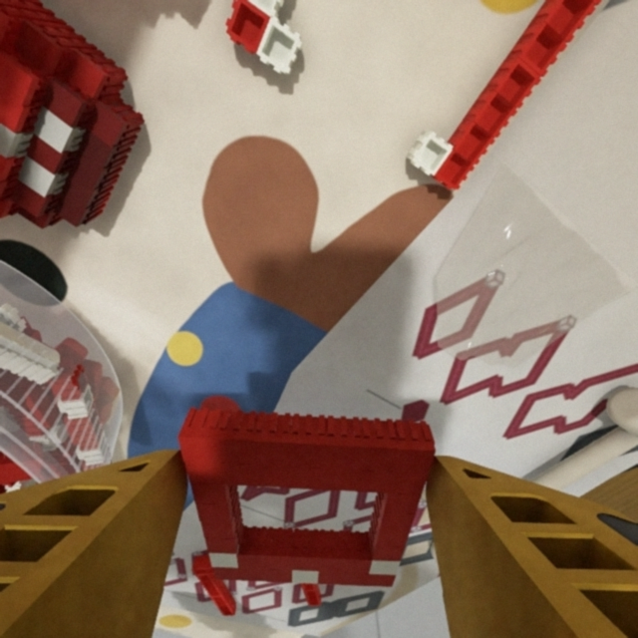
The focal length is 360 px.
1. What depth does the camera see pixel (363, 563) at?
about 4.3 in
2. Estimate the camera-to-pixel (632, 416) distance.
about 5.6 in
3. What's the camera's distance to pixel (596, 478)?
about 7.5 in
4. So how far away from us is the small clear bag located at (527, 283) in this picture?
about 4.9 in
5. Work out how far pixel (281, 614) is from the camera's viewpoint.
about 11.1 in
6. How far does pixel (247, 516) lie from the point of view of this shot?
about 8.2 in
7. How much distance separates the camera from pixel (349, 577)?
about 4.5 in
